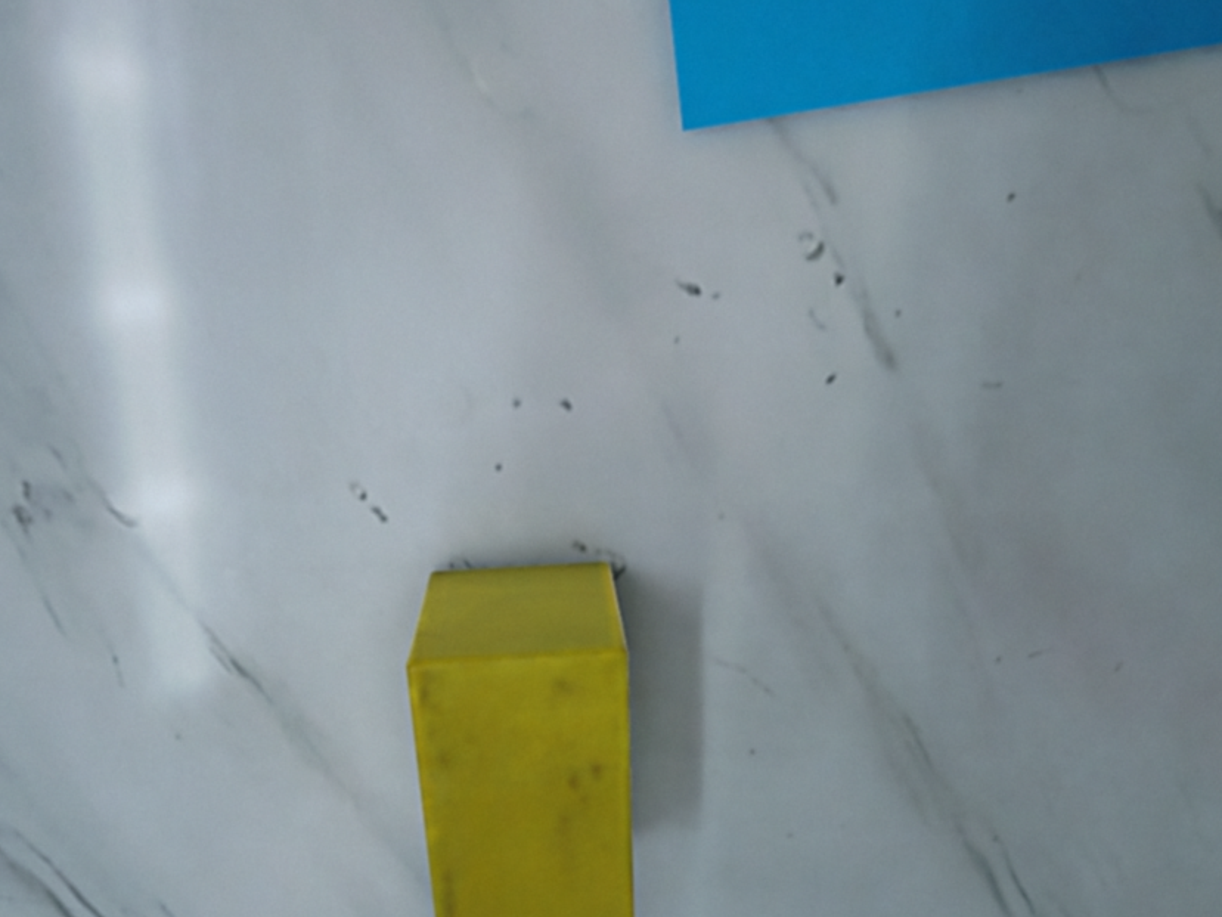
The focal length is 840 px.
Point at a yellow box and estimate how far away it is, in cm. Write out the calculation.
Location: (529, 818)
Endpoints: (419, 782), (631, 770)
Span in the image = sqrt((631 - 419)**2 + (782 - 770)**2) = 212 px
Actual span ~ 2.9 cm
Distance = focal length * actual span / span in the image = 840 * 2.9 / 212 = 11.5 cm
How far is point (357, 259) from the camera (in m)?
0.124
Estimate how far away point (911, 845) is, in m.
0.160
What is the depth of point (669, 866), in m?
0.160
